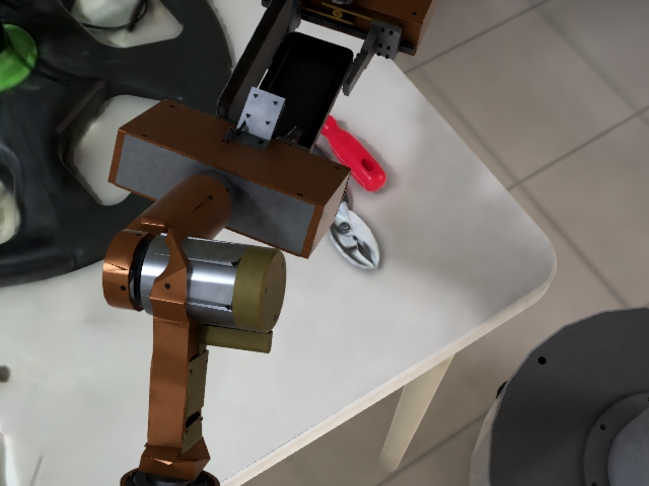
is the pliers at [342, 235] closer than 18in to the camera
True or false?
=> False
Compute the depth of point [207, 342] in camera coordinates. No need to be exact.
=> It's roughly 23in from the lens.
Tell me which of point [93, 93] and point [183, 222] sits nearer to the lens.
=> Point [183, 222].
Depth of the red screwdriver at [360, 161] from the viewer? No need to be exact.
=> Approximately 43in.
